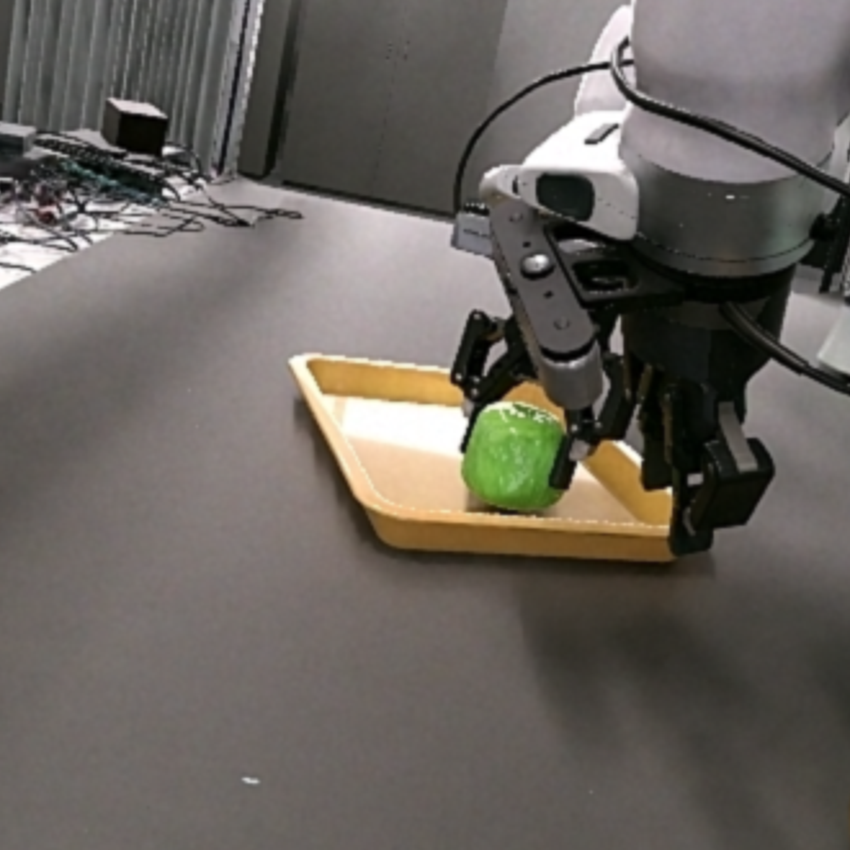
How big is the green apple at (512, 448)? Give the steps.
Physical size ≈ 7.7 cm
Endpoints: (512, 401), (512, 509)
Size in the image = 509 − 401 = 108 px
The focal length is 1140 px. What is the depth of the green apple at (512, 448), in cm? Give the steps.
Distance from the camera = focal length × physical size / size in the image = 1140 × 7.7 / 108 = 81.3 cm
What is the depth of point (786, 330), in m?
1.734
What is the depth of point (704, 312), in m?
0.496
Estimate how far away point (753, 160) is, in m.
0.445
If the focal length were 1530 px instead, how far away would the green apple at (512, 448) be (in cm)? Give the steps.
Distance from the camera = focal length × physical size / size in the image = 1530 × 7.7 / 108 = 109.1 cm
